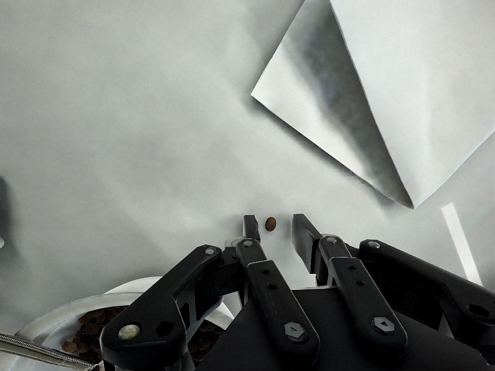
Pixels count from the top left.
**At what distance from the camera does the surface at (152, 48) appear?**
14.3 cm

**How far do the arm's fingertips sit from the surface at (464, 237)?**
15.3 cm

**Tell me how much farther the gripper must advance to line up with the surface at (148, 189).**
0.7 cm

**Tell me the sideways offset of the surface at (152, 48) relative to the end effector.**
left by 7.1 cm

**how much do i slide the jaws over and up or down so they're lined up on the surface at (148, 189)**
left by 8.1 cm and up by 2.7 cm

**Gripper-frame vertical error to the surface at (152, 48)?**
up by 11.0 cm

